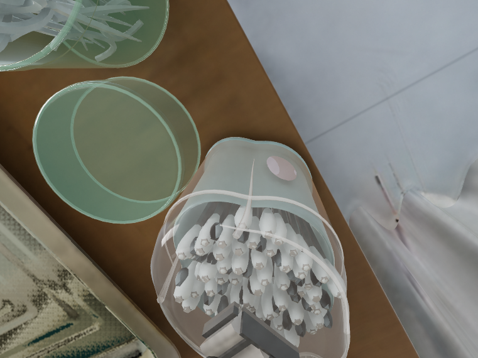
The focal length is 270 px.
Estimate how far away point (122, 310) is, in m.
0.144
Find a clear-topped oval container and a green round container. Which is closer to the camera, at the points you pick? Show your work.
Clear-topped oval container: pixel (220, 238), depth ≈ 5.8 cm
Green round container: pixel (130, 133), depth ≈ 10.5 cm
Comparison: 5.8 < 10.5
Closer: clear-topped oval container
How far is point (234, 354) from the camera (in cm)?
5.5
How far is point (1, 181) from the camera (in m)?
0.116
